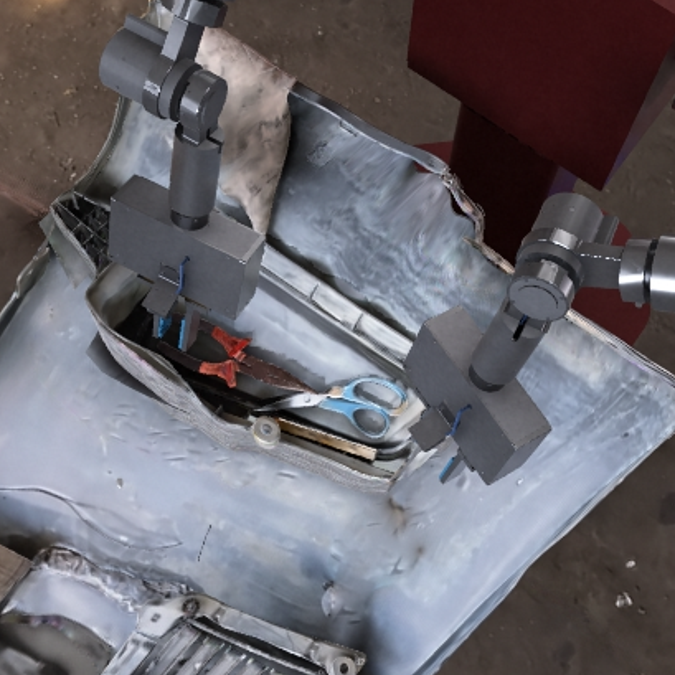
how far away is the spot at (185, 38) from the camera in this shot Answer: ~3.0 ft
Depth reading at the spot at (43, 547)? Answer: ~4.3 ft
Tell me the distance between the blue handled scissors at pixel (287, 400) and the pliers at pixel (246, 368). Answer: ~0.2 ft
Does the spot at (434, 576) lie beyond 2 ft of the camera? Answer: Yes
ok so the pliers at pixel (246, 368) and the spot at (558, 301), which one is further away from the camera in this shot Answer: The pliers at pixel (246, 368)
Next, the distance between the spot at (43, 547) and the spot at (434, 576). Answer: ~1.6 ft
